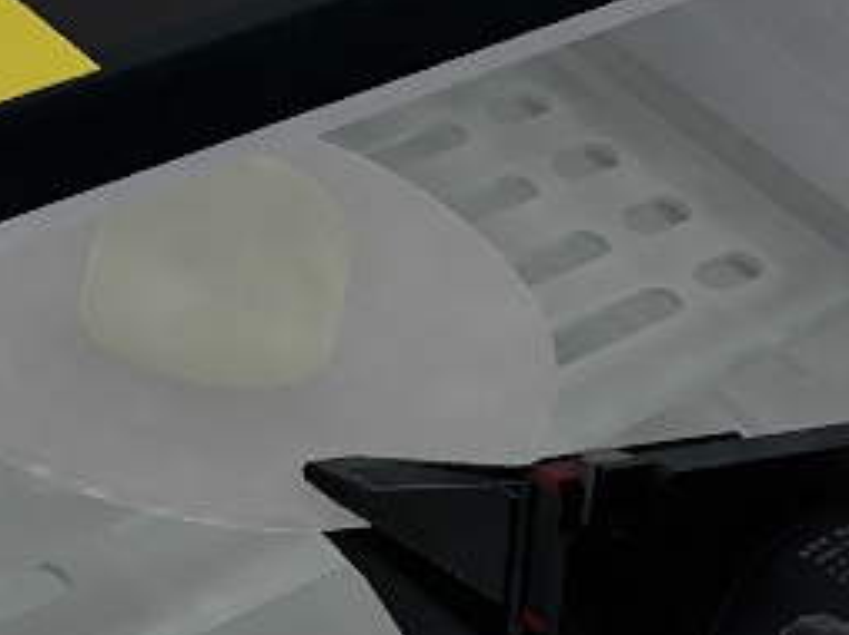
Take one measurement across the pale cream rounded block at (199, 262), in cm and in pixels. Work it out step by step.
Physical span ≈ 5.3 cm
Endpoints: (93, 239), (344, 295)
Span in pixels = √((344 - 93)² + (295 - 239)²) = 257 px
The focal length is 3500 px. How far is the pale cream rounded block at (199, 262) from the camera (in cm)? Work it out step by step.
Depth = focal length · physical span / span in pixels = 3500 · 5.3 / 257 = 72.2 cm
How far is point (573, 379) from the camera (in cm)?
81.2
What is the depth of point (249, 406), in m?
0.734
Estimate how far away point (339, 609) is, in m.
1.057
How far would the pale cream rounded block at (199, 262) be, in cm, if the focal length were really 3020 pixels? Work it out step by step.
Depth = focal length · physical span / span in pixels = 3020 · 5.3 / 257 = 62.3 cm
